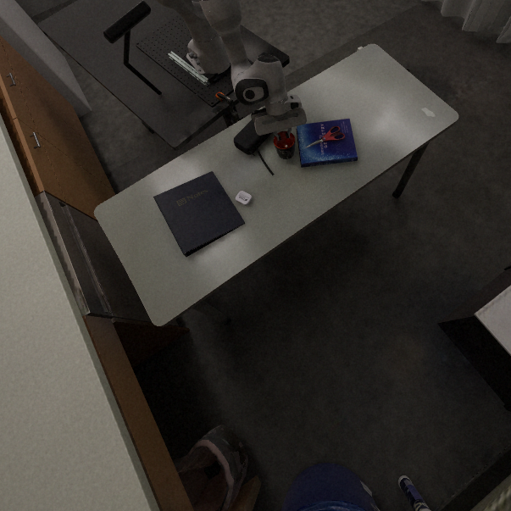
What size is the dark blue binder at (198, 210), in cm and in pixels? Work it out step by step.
Real size ≈ 25.6 cm
Edge pixels: (169, 227), (227, 194)
Apparent size = √((227 − 169)² + (227 − 194)²) = 67 px
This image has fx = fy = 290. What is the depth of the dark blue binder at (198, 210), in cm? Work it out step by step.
Depth = focal length × real size ÷ apparent size = 290 × 25.6 ÷ 67 = 110.8 cm
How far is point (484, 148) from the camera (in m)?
2.06
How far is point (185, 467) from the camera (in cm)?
124.7
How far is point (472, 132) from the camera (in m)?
2.11
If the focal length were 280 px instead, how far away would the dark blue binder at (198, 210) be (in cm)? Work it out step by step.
Depth = focal length × real size ÷ apparent size = 280 × 25.6 ÷ 67 = 107.0 cm
